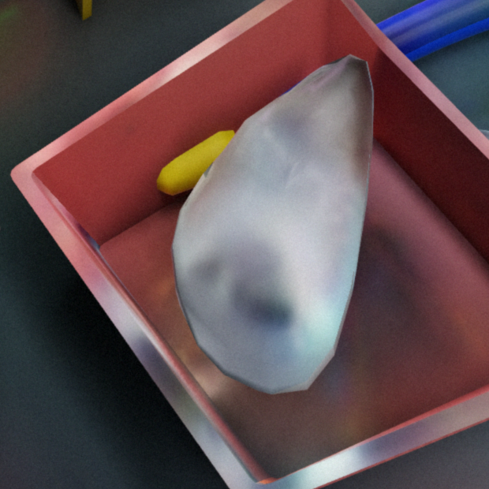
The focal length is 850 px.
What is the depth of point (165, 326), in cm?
26.5
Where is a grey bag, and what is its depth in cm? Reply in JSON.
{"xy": [247, 300], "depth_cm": 20.0}
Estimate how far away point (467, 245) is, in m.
0.260
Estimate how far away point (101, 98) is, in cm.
30.9
